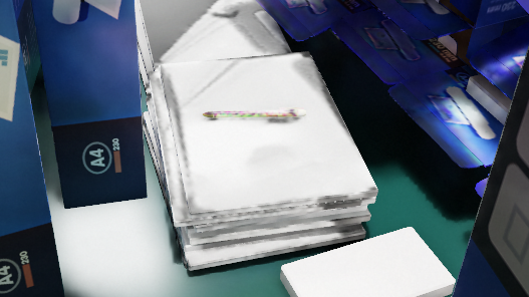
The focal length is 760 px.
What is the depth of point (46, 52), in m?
0.55
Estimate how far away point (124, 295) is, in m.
0.58
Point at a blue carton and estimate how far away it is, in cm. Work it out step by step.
Position in the image: (85, 136)
Endpoints: (38, 49), (137, 42)
Span in pixels = √((137 − 38)² + (49 − 42)²) = 99 px
Actual span ≈ 7.2 cm
Distance = focal length × actual span ÷ span in pixels = 760 × 7.2 ÷ 99 = 55.3 cm
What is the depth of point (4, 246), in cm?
51.0
